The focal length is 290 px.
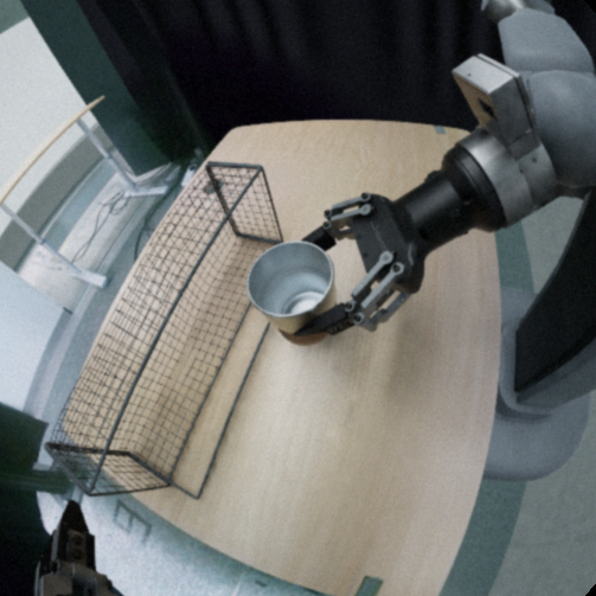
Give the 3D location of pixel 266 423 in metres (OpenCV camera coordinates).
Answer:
(-0.035, 0.140, 0.300)

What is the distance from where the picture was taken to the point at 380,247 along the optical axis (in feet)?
0.692

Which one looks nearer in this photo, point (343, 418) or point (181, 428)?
point (343, 418)

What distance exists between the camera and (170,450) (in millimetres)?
297

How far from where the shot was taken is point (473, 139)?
153 mm

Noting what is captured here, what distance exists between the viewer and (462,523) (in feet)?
0.652

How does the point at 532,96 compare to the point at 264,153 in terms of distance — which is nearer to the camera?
the point at 532,96

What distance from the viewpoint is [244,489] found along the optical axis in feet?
0.872

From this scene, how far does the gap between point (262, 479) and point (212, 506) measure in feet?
0.237

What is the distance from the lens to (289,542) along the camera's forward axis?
22.8 cm

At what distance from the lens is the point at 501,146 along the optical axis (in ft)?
0.448

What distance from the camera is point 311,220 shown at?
43.1cm

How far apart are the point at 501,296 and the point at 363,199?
0.707m

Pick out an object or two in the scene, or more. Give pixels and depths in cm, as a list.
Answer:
- black wire mesh basket (269, 239): 42.5 cm
- silver metal cup (305, 280): 31.0 cm

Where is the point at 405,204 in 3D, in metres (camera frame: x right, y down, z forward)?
(0.078, -0.067, 0.192)

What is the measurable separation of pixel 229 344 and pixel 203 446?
0.437ft

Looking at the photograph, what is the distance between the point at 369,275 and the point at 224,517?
0.975 feet

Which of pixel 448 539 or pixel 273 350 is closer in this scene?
pixel 448 539
